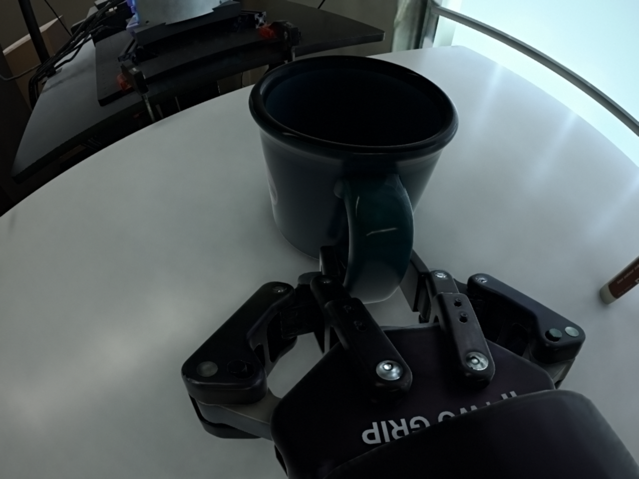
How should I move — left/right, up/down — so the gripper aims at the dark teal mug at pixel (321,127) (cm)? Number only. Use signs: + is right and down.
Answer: -2.2, -7.1
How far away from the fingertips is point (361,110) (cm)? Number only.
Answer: 10.1
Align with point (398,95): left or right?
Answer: right
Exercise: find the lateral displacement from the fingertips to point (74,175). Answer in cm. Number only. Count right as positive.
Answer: -27.7
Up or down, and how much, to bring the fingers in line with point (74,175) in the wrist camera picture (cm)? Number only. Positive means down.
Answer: -4.8
